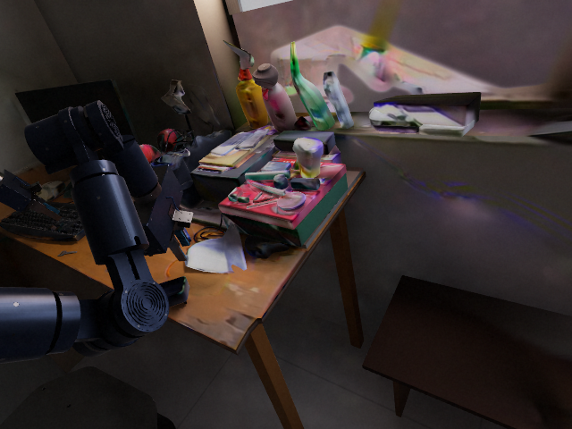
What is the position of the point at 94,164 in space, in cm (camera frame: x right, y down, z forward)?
(-26.2, -6.9, 46.8)

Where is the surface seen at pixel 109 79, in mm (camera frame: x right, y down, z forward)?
(-521, -397, 1012)

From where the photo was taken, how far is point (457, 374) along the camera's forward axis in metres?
0.852

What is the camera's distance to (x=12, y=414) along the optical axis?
3.290ft

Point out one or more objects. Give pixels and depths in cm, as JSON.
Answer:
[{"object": "pale round disc", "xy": [296, 198], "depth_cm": 75.3}, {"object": "pale bottle", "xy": [331, 89], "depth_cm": 89.0}, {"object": "white container", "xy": [310, 165], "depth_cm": 80.9}, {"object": "green bottle", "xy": [311, 105], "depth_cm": 93.9}, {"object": "carton", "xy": [310, 222], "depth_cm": 76.3}]

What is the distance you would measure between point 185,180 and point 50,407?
77.5cm

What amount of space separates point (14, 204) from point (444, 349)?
1.156m

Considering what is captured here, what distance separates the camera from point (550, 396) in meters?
0.777

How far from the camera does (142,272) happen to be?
477 millimetres

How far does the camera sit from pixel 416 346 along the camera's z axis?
0.928 meters

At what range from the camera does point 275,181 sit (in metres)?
0.813

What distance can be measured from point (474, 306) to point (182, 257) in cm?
79.4

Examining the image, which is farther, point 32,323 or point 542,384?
point 542,384

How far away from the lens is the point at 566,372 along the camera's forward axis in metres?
0.810

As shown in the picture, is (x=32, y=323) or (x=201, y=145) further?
(x=201, y=145)

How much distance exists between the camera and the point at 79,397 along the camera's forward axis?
100.4cm

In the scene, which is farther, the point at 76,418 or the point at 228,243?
the point at 76,418

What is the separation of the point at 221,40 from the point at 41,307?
0.897m
